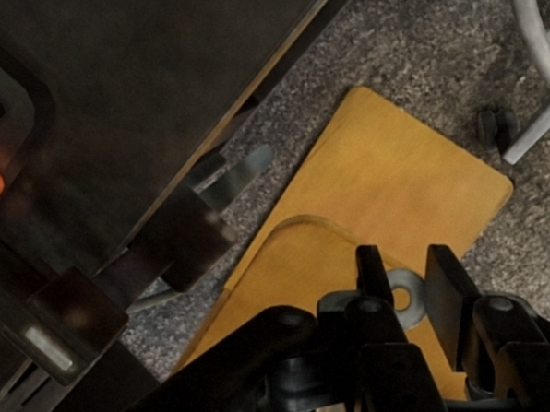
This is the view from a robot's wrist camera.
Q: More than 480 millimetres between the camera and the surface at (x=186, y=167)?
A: no
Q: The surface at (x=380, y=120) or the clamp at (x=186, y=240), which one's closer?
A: the clamp at (x=186, y=240)
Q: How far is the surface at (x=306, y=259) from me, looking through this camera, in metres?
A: ~0.27 metres
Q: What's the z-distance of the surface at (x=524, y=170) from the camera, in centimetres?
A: ~89 centimetres
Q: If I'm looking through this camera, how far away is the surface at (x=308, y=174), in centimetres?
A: ~94 centimetres
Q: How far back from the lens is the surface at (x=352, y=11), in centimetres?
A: ~87 centimetres
